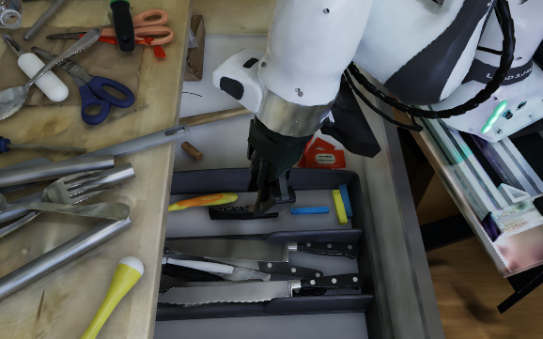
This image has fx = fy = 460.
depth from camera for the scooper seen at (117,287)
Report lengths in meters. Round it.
0.50 meters

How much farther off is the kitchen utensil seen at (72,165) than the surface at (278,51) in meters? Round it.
0.16 meters

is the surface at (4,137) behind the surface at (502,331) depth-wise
no

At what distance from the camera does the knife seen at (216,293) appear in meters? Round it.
0.68 meters

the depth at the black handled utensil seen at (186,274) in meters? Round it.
0.71 meters

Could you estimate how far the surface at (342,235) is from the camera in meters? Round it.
0.73 meters

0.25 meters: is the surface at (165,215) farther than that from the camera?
yes

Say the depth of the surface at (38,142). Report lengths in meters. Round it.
0.64 meters

